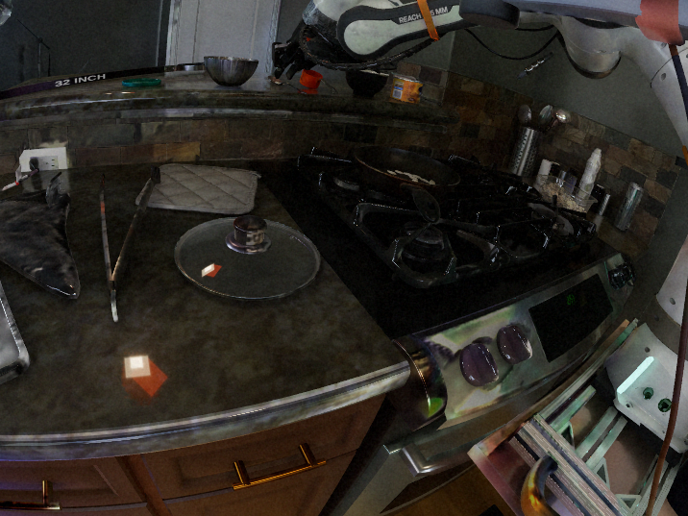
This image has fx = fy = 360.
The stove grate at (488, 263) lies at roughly 51.8cm from the camera.
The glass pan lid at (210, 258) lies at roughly 41.3cm from the camera.
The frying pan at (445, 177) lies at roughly 67.6cm from the camera.
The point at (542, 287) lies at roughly 54.2cm from the camera.
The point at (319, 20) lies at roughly 58.9cm from the camera.
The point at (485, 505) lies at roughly 103.9cm from the camera.
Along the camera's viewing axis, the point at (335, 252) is 51.8cm out.
